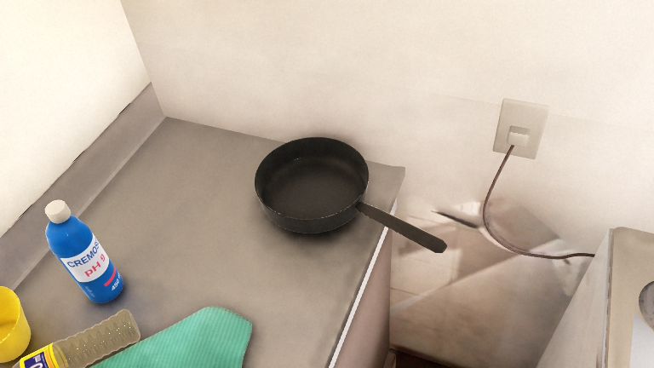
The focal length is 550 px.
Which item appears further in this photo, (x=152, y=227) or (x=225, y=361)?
(x=152, y=227)

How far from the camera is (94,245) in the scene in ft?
2.80

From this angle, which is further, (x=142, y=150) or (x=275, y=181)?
(x=142, y=150)

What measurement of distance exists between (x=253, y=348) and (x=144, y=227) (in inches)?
13.67

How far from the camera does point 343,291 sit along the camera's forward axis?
0.91 m

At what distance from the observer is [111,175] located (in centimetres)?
114.3

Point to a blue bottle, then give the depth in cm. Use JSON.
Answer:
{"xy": [91, 256], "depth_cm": 85.2}

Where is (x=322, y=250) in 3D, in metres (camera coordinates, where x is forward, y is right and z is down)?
(0.977, -0.008, 0.118)

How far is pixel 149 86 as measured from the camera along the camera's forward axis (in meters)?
1.20

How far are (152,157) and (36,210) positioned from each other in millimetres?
268

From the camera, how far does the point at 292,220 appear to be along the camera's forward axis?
95.9 cm

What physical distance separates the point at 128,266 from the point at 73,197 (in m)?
0.20

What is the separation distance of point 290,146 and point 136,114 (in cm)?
35.5

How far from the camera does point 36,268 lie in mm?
994

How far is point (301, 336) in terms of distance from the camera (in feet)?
2.84

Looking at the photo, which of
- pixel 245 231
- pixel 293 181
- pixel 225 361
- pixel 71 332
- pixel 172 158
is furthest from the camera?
pixel 172 158

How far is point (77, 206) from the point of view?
1074mm

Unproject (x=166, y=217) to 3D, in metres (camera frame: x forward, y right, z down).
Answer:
(1.056, -0.310, 0.065)

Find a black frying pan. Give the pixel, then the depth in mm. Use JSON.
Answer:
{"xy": [318, 193], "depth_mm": 1066}
